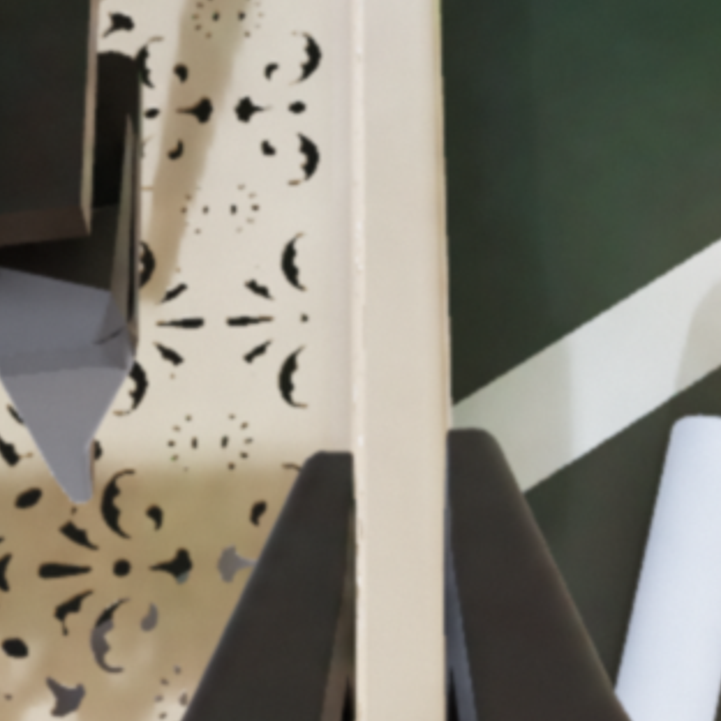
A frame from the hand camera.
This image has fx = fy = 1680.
Q1. Taking 700 mm as the threshold, is the white pole located at (671, 657) beyond it from the camera?
A1. nope

Q2. What's the spatial distance between the white pole located at (671, 657) and point (179, 692) in mm? Number only.
A2. 92

Q3. Could you check if point (42, 551) is closer to the camera than 200 mm?
A3. nope

Q4. What distance separates point (190, 585) from the camera in mm? Number only.
A4. 331

Q5. What depth does the camera see point (179, 692) at in mm? Number only.
A5. 322

Q6. Point (322, 504) is how far from point (199, 588) in mm? Number only.
A6. 222

Q7. Estimate how far from the lens point (169, 662) is. Measure in mm. Number only.
A7. 325

